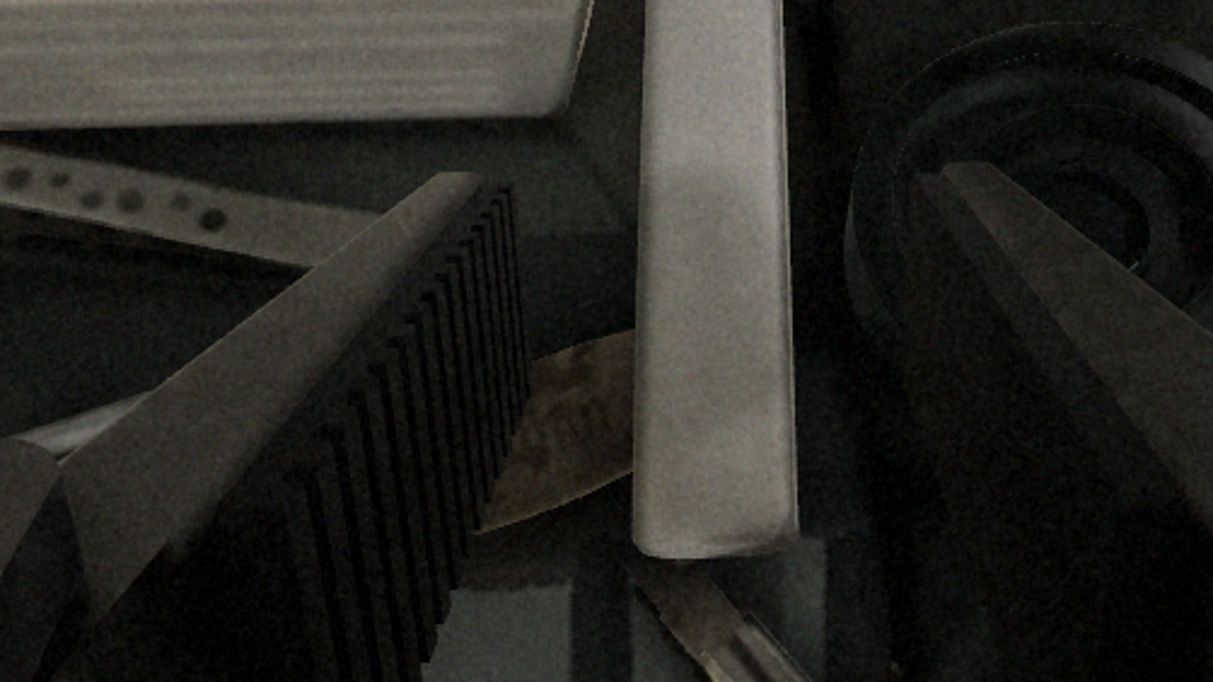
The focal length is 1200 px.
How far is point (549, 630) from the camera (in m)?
0.15
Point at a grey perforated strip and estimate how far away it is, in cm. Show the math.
Location: (286, 228)
Edge pixels: (151, 249), (162, 169)
Apparent size = sqrt((162 - 151)^2 + (249 - 169)^2) = 81 px
Physical size: about 1.1 cm
Distance from the camera = focal length * physical size / apparent size = 1200 * 1.1 / 81 = 16.3 cm
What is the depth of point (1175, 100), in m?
0.15
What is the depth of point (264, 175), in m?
0.18
